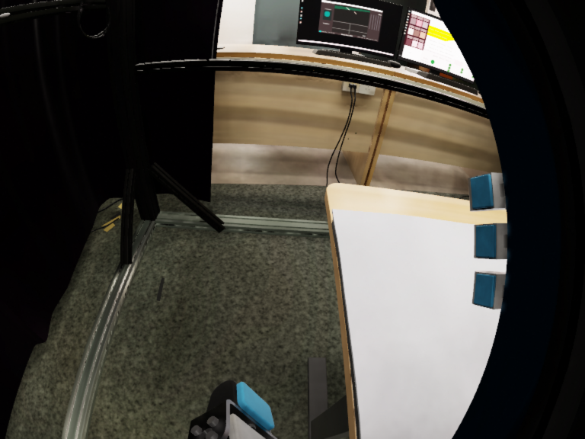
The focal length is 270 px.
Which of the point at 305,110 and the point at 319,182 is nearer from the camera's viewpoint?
the point at 305,110

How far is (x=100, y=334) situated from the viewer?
73.2 cm

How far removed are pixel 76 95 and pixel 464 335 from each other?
1440 millimetres

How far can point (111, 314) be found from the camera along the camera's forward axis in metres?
0.803

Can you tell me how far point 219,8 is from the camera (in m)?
0.720

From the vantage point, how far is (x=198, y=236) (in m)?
1.215

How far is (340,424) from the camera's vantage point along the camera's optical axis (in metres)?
0.384

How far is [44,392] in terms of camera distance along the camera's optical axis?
0.524 m

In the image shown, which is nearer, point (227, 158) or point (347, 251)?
point (347, 251)

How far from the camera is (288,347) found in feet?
2.824

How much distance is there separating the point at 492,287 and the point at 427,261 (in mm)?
153

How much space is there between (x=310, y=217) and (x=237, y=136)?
59.4 cm

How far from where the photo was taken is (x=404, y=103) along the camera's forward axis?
1319 millimetres

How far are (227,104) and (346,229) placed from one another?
1206 millimetres

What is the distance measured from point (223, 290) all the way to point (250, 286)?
0.108m

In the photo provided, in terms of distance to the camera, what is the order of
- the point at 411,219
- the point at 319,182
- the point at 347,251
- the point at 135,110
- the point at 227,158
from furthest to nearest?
the point at 227,158, the point at 319,182, the point at 135,110, the point at 411,219, the point at 347,251

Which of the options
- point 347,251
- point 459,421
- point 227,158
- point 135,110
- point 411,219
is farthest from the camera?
point 227,158

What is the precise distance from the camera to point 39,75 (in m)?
0.549

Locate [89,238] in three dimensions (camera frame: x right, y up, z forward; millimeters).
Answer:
(-1032, -95, 1108)

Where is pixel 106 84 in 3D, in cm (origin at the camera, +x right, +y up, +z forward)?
(-80.3, 58.0, 87.4)

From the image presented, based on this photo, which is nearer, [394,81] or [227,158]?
[394,81]

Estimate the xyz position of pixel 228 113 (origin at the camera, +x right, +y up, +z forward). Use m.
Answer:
(-0.337, 0.556, 1.317)

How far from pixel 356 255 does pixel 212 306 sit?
807mm
